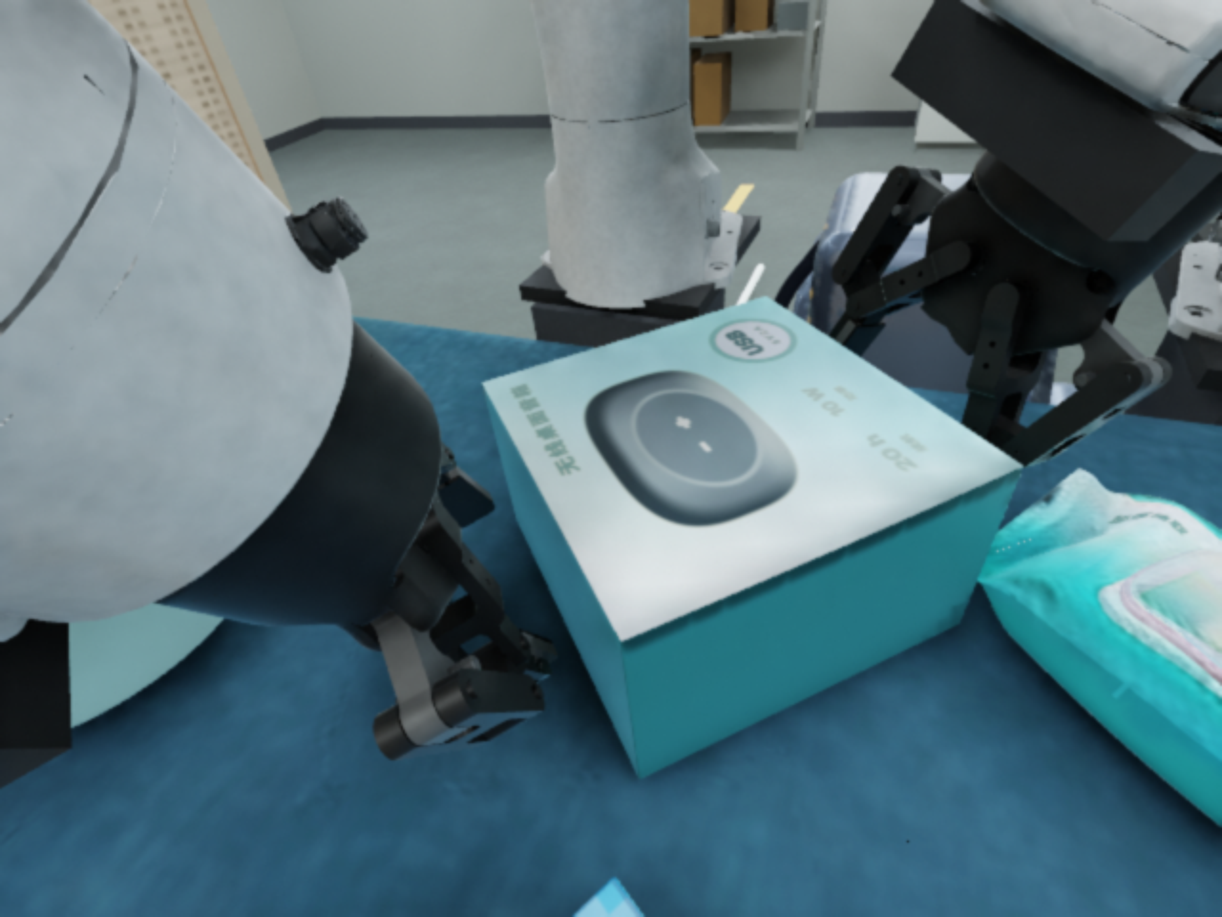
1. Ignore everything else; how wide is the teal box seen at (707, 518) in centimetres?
17.6 cm
